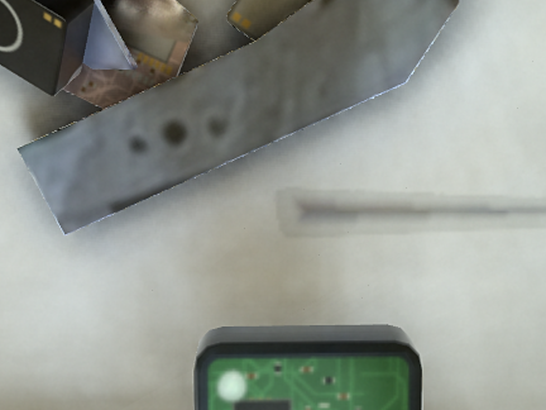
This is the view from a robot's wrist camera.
Pixel x=351, y=95 sits 0.242 m from the camera.
The segment joining pixel x=97, y=220 and pixel x=334, y=387 has a length of 0.087 m.
Seen from the camera, of pixel x=197, y=87 and pixel x=334, y=387 the further one is pixel x=197, y=87.
The depth of pixel x=230, y=101 is 0.245 m.
Pixel x=114, y=80 and pixel x=197, y=87 are 0.024 m apart.
Measured point to point, pixel x=230, y=101 and pixel x=351, y=95 are 0.027 m apart.
